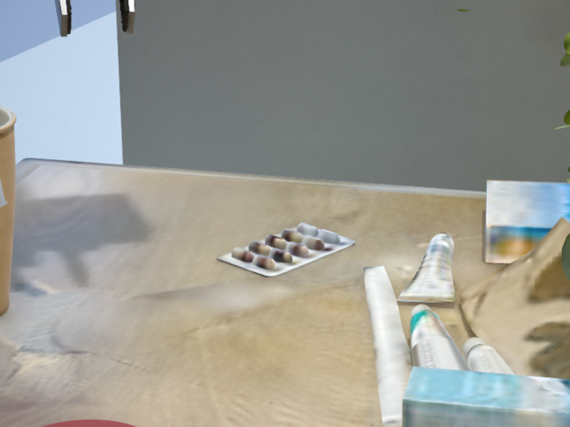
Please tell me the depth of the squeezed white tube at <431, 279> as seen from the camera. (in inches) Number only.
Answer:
41.1
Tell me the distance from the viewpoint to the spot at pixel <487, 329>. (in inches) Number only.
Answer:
37.7
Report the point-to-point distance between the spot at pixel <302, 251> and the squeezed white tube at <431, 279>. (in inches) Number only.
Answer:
4.0
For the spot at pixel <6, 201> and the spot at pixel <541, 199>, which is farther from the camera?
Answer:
spot at pixel <541, 199>
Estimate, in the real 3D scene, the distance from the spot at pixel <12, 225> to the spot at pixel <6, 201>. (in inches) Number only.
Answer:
1.0
